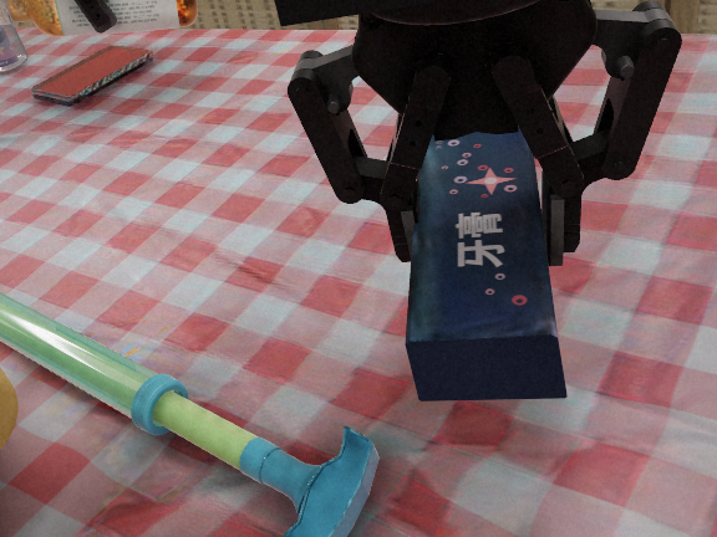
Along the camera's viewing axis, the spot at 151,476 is 33.8cm out.
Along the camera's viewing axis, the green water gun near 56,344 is 38.3cm out.
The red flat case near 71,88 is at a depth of 74.0cm.
